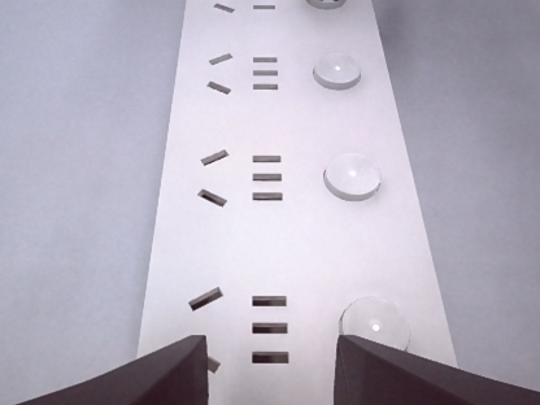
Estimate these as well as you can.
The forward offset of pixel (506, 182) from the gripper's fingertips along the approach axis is 8.8 cm.
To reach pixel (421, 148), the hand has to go right.
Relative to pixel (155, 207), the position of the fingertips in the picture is lower.
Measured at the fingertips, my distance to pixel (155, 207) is 9.0 cm.
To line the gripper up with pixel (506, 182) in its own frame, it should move 8.7 cm to the right and 1.8 cm up.
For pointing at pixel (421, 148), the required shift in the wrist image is up.
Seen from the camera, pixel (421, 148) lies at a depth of 16.1 cm.
